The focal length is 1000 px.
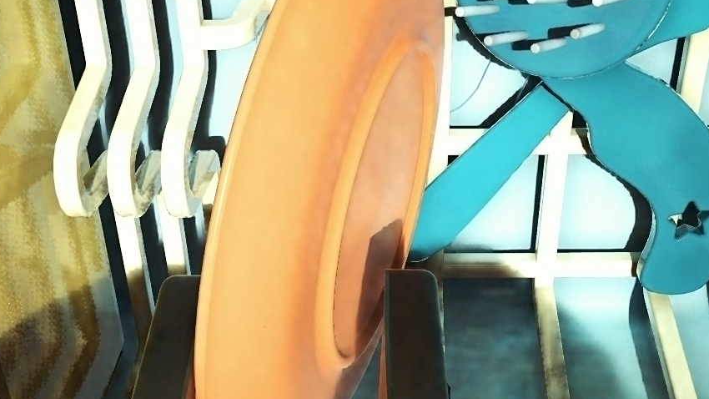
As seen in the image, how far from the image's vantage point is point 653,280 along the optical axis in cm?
21.0

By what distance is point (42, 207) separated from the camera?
17.3 centimetres

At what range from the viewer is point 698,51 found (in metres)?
0.189

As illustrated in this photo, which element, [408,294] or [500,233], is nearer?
[408,294]

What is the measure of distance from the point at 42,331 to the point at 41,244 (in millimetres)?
15

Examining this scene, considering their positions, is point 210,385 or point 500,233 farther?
point 500,233

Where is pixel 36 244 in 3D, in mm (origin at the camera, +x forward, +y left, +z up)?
(171, 54, -8)

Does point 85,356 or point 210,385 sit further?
point 85,356

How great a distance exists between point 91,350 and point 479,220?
8.6 cm

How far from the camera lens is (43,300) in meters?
0.175

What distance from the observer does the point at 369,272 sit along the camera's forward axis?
0.161 meters

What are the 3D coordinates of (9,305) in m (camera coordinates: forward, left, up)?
(0.162, 0.055, -0.017)

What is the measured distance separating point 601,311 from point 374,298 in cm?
8.1

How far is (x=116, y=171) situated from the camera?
0.160 meters

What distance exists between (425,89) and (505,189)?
5.4 cm

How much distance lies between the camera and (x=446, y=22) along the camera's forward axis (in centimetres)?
18.8

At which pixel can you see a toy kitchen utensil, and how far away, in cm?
(589, 67), 17.3 cm

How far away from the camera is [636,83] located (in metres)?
0.185
